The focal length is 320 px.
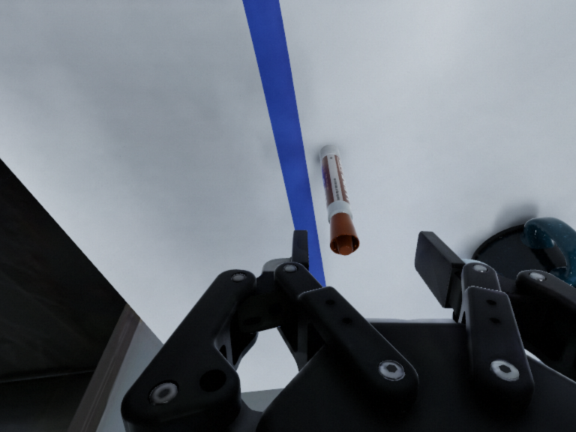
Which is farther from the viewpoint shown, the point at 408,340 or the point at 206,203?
the point at 206,203

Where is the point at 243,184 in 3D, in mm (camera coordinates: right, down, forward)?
(-42, -30, 308)

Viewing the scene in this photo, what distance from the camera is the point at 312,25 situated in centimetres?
22.0

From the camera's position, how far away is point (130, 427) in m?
0.066

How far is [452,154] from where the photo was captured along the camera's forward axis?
28.1 centimetres

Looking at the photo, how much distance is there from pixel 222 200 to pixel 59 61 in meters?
0.159

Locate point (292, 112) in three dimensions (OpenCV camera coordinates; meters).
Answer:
(0.004, -0.085, 0.261)

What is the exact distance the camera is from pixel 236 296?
0.342 feet

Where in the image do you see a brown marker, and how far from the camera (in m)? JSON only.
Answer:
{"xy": [331, 151], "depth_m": 0.267}

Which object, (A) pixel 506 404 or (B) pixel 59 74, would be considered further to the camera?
(B) pixel 59 74

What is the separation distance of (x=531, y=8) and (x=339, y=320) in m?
0.263

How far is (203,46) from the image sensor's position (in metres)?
0.232

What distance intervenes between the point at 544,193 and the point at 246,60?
0.318m

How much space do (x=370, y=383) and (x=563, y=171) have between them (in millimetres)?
347

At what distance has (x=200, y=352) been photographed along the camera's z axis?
0.081 metres

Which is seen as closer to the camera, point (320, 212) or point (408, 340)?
point (408, 340)

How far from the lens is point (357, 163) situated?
0.950 ft

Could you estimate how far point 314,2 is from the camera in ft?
0.694
